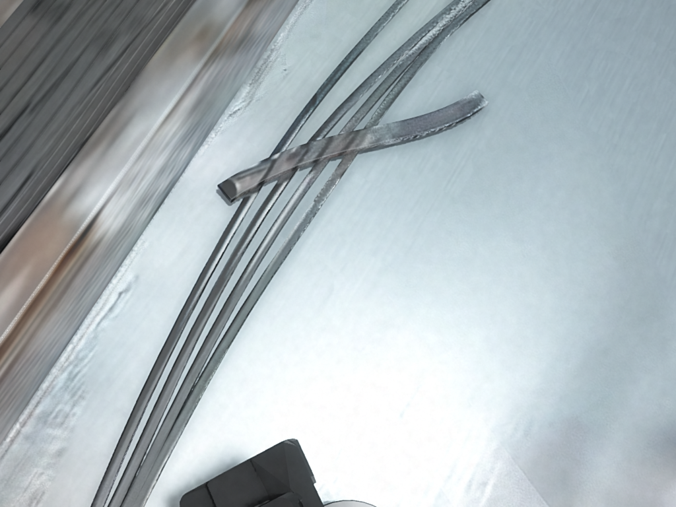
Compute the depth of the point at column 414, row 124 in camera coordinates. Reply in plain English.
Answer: The point at column 414, row 124 sits about 54.7 cm away.
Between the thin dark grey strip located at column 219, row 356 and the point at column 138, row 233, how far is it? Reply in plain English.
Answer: About 10.5 cm apart.
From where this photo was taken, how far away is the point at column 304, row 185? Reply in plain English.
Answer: I'd say 51.5 cm.
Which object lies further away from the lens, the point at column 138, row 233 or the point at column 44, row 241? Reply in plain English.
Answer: The more distant is the point at column 138, row 233.
